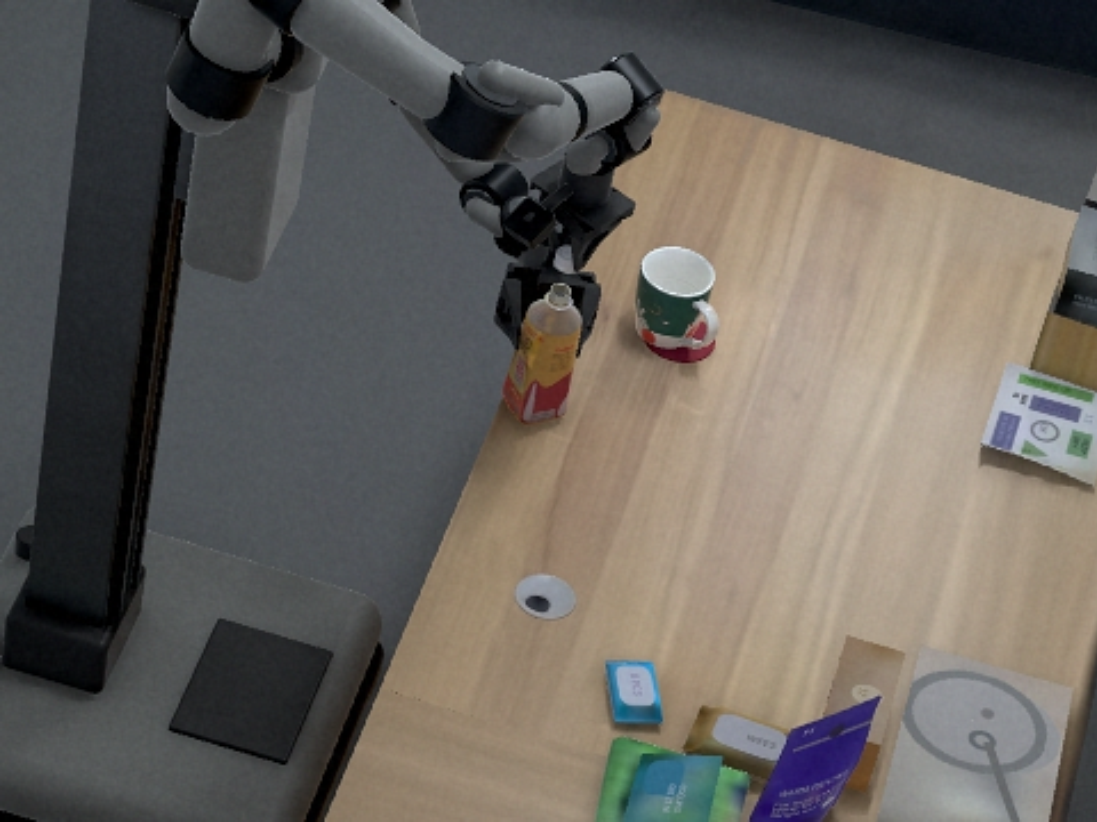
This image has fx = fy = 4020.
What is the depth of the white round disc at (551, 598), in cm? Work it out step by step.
Real span ~ 6.7 cm
Edges: (514, 598), (575, 598)
Span in the image = 575 - 514 = 61 px
Distance from the camera = focal length * real span / span in the image = 4020 * 6.7 / 61 = 441.5 cm
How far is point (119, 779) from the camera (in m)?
4.745
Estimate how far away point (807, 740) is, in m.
4.062
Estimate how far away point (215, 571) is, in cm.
502.5
